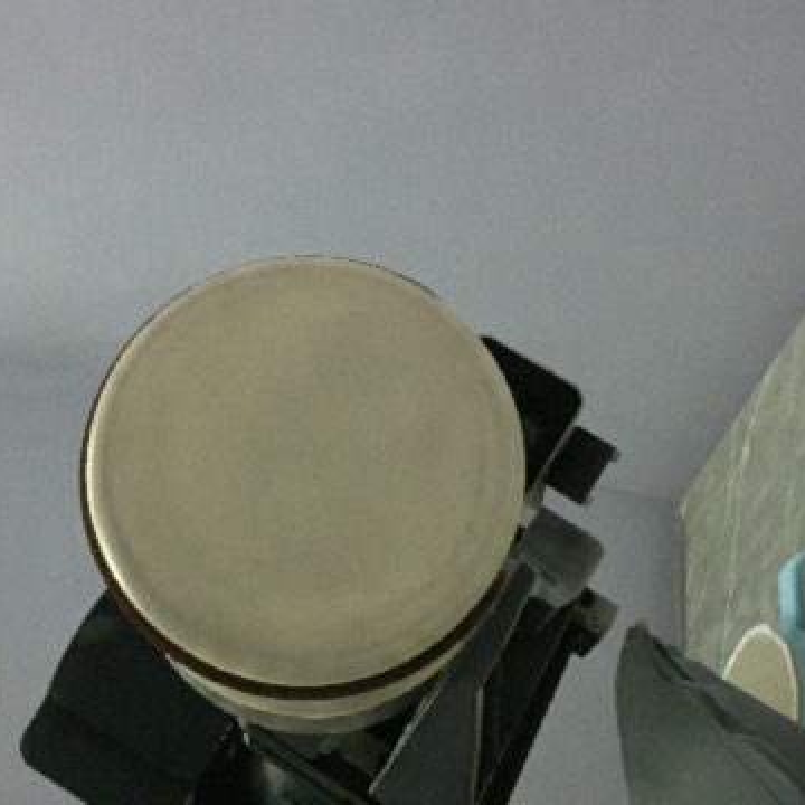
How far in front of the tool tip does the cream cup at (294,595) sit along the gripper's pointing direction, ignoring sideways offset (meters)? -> About 0.008 m, forward only.
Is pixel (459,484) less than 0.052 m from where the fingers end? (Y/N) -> Y
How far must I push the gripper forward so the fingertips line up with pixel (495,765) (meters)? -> Approximately 0.041 m.
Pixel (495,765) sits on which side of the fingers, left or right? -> I'm going with right.
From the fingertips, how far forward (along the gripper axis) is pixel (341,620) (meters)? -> Roughly 0.005 m.
